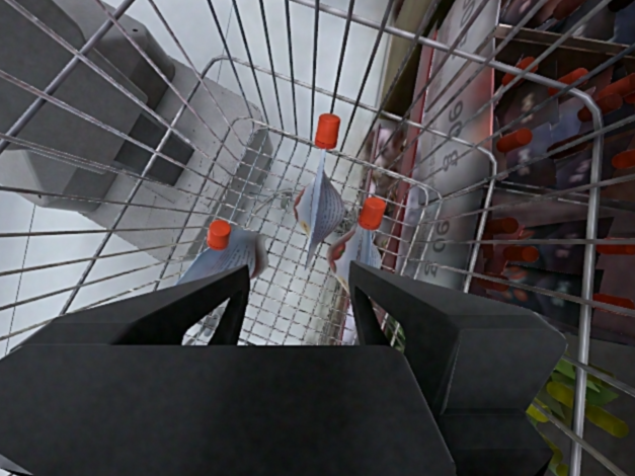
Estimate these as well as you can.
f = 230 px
Q: I need to know which of the wire shopping cart at (x=573, y=91) and the surface at (x=522, y=4) is farther from the camera.
[A] the wire shopping cart at (x=573, y=91)
[B] the surface at (x=522, y=4)
A: [B] the surface at (x=522, y=4)
Q: Depth reading at the surface at (x=559, y=415)?
[A] 10.2 inches
[B] 18.3 inches
[C] 32.9 inches
[D] 59.1 inches
A: [A] 10.2 inches
Q: For this image, determine the depth of the surface at (x=544, y=372).
[A] 0.8 inches
[B] 1.8 inches
[C] 3.7 inches
[D] 0.4 inches
A: [B] 1.8 inches
Q: Tell me which of the surface at (x=427, y=461) and the surface at (x=439, y=125) is more distant from the lens.
[A] the surface at (x=427, y=461)
[B] the surface at (x=439, y=125)
A: [B] the surface at (x=439, y=125)
Q: Who's closer to the camera, the surface at (x=187, y=276) or the surface at (x=397, y=49)?
[A] the surface at (x=187, y=276)
[B] the surface at (x=397, y=49)
A: [A] the surface at (x=187, y=276)
Q: How long would a straight line from the surface at (x=544, y=372) to the wire shopping cart at (x=573, y=91) be?
[A] 11.9 inches
[B] 31.6 inches
[C] 7.3 inches
[D] 19.4 inches
A: [C] 7.3 inches
